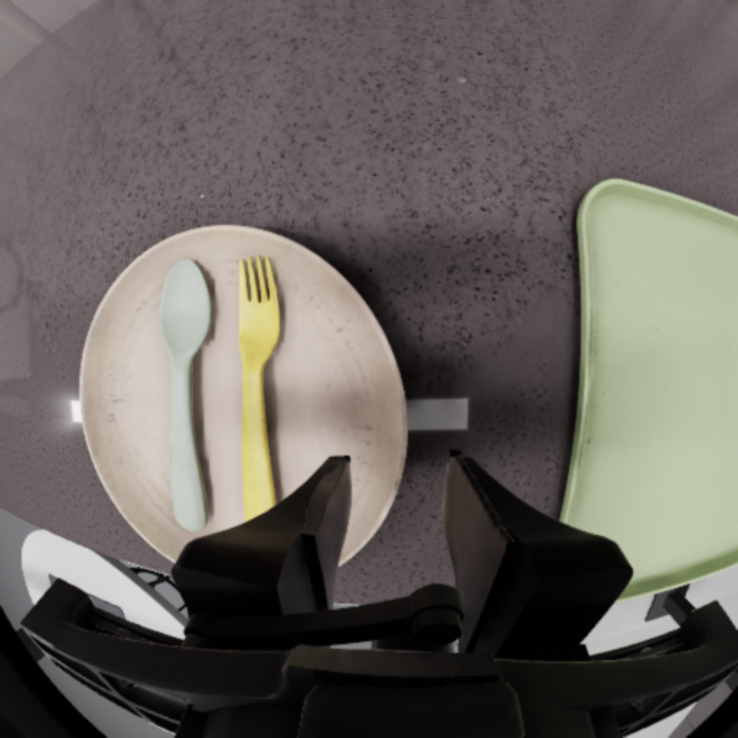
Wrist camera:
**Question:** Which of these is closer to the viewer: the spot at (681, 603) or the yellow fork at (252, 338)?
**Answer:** The yellow fork at (252, 338) is closest.

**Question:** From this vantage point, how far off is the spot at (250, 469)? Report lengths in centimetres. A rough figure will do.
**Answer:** Depth: 18 cm.

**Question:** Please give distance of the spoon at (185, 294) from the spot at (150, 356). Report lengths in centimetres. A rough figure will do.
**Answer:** I'd say 5 cm.

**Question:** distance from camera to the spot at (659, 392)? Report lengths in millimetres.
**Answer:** Looks like 166 mm.

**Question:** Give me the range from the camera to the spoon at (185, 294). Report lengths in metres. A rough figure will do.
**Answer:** Estimated at 0.18 m.

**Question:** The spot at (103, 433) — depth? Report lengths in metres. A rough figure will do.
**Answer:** 0.18 m, roughly.

